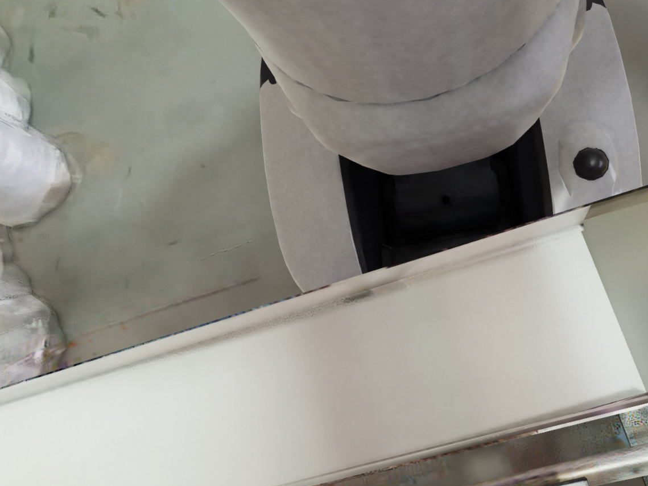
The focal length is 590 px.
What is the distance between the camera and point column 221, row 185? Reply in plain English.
It's roughly 1.4 meters from the lens.
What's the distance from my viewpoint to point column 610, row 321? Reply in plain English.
0.4 meters or so.
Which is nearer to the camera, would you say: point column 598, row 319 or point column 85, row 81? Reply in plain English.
point column 598, row 319
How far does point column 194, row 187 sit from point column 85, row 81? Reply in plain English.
I get 0.5 meters.
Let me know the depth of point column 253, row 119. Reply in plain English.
The depth is 1.4 meters.
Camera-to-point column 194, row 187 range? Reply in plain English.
I'd say 1.4 meters.
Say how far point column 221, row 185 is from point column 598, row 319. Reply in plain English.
Roughly 1.1 meters in a straight line.
